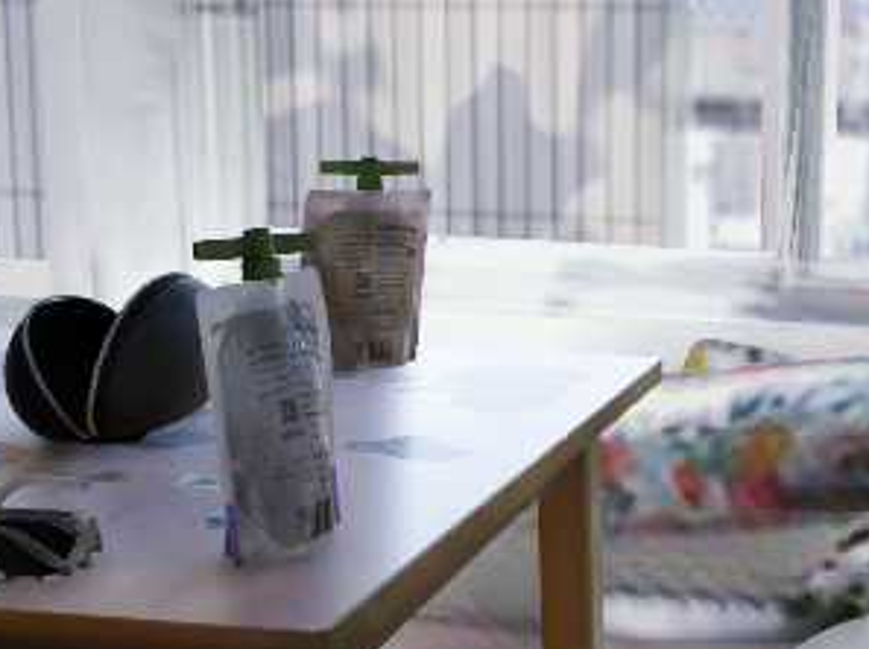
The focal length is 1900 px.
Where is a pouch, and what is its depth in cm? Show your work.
Position in the image: (288, 486)
Endpoints: (258, 280), (288, 557)
Apparent size = √((288 - 258)² + (557 - 280)²) = 279 px
Physical size ≈ 11.2 cm
Distance from the camera = focal length × physical size / apparent size = 1900 × 11.2 / 279 = 76.3 cm
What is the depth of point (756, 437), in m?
2.205
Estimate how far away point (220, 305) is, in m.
0.746
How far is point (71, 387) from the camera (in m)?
1.051
